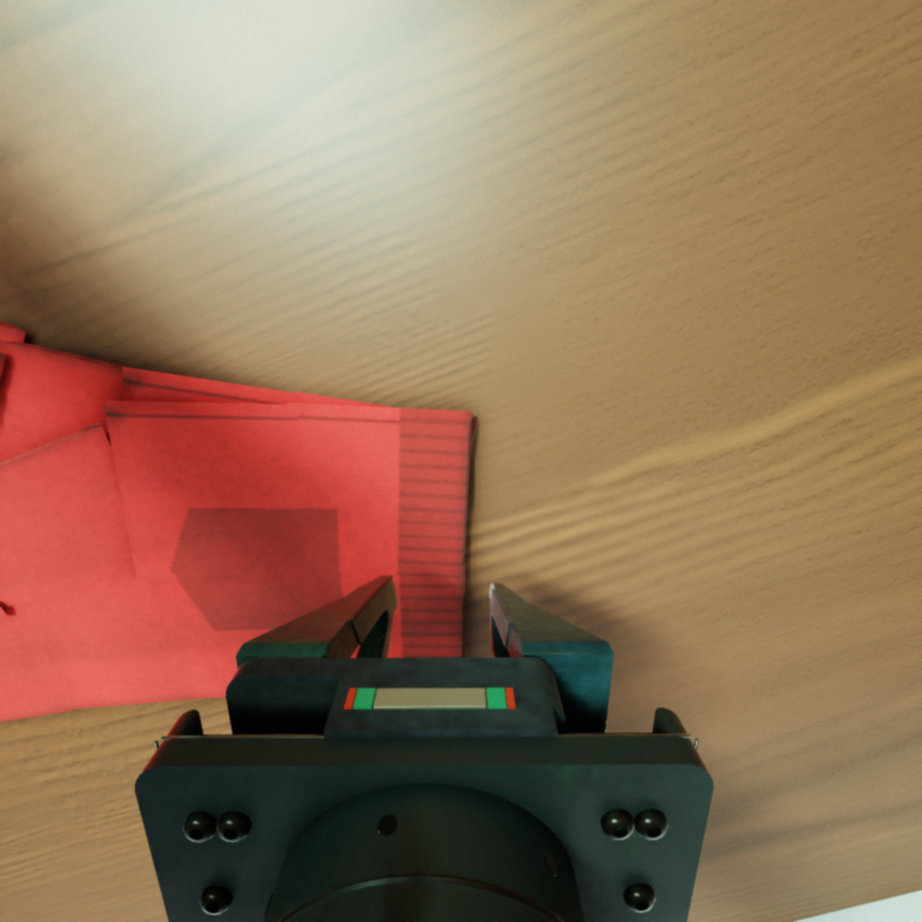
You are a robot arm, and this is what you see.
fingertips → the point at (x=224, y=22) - 9.1 inches
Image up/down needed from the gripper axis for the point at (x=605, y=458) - up
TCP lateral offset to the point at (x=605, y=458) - right 3.0 inches
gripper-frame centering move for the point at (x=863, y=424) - right 7.6 inches / up 2.2 inches
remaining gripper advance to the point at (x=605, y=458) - 2.2 inches
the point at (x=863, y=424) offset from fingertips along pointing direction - 2.1 inches
